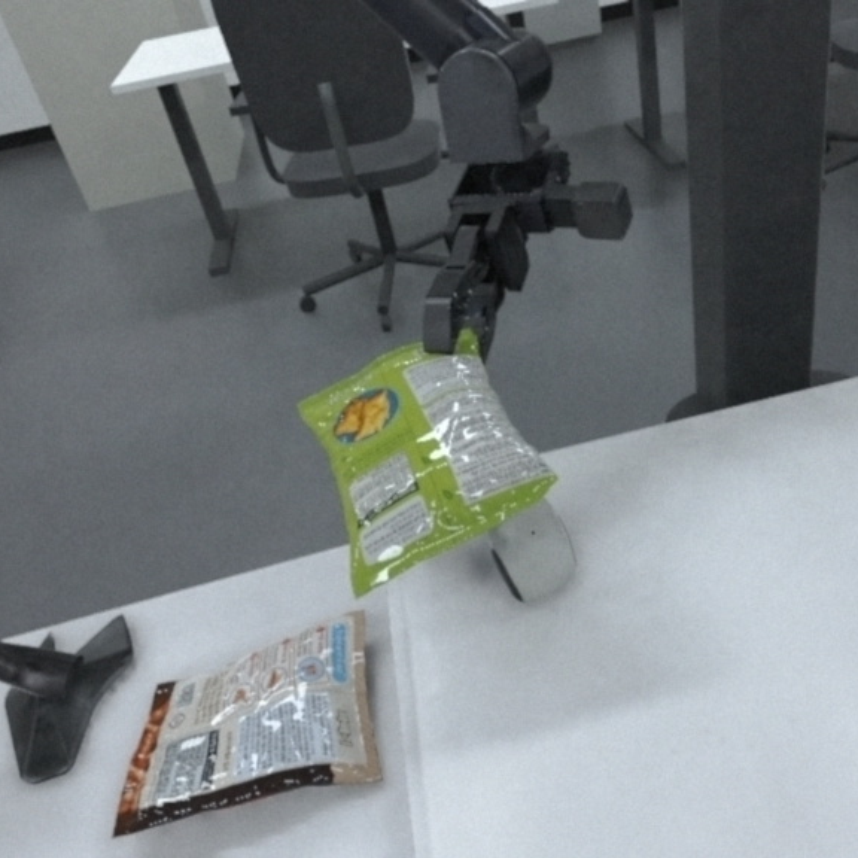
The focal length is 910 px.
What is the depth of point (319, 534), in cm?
210.0
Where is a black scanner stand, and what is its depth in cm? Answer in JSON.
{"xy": [49, 739], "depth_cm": 78.5}
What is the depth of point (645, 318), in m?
2.666
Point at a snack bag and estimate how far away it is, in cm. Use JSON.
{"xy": [233, 730], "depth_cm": 73.5}
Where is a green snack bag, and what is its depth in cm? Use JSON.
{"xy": [452, 452], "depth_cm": 69.1}
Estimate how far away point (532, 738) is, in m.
0.679
